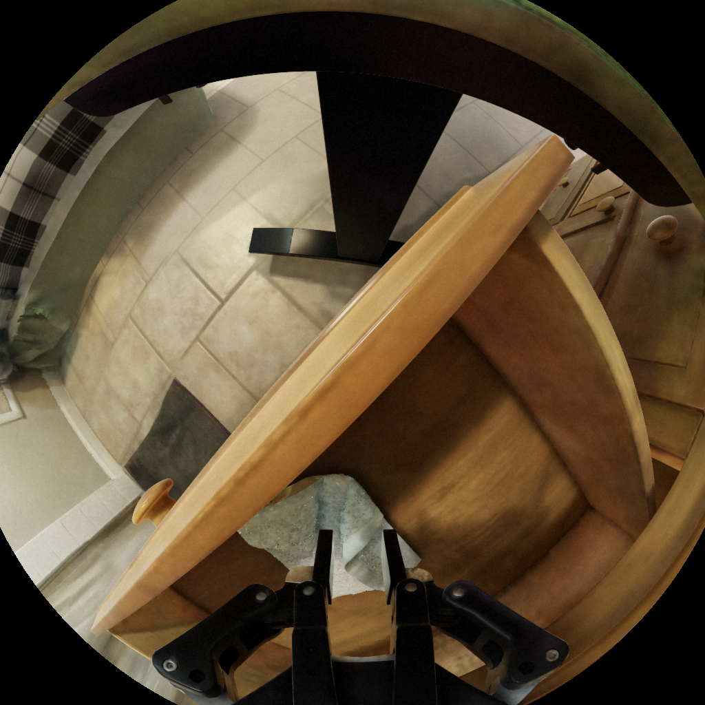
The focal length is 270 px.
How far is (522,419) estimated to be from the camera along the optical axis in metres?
0.198

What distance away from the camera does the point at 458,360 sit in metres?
0.190

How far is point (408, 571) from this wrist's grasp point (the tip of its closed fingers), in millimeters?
38

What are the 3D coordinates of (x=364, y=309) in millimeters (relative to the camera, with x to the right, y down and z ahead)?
(3, -10, 63)

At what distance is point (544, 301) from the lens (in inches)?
3.21

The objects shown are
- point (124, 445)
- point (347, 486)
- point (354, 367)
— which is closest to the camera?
point (354, 367)

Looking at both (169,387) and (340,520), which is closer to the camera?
(340,520)

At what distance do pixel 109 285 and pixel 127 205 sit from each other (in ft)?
1.076

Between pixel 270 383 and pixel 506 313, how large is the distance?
2.572 feet

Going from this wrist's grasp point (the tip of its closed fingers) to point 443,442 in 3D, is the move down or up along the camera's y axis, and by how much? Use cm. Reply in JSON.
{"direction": "up", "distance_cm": 3.1}

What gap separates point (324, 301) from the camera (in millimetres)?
798

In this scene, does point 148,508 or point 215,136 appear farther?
point 215,136

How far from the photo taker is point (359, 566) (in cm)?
18.2

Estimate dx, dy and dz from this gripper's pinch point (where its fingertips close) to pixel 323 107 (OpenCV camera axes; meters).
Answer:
(-0.025, -0.291, 0.027)

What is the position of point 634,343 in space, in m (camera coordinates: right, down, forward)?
(0.233, -0.008, 0.137)

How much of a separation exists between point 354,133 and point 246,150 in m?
0.859

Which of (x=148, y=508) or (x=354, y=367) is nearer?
(x=354, y=367)

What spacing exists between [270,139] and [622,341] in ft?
3.569

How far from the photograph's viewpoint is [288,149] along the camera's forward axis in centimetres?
73.9

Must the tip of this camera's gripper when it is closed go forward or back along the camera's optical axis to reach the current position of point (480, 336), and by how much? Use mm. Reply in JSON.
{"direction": "forward", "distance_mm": 48}

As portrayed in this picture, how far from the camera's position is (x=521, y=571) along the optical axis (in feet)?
0.738

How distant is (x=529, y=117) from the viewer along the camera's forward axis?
0.105 meters

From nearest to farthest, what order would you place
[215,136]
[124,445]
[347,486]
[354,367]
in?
[354,367]
[347,486]
[215,136]
[124,445]

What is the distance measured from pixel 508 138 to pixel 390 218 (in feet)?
3.247

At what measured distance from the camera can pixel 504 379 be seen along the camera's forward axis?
19.6 centimetres

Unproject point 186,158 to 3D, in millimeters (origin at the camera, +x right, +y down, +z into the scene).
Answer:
(-642, -751, 722)

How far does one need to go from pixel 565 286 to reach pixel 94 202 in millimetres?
1147
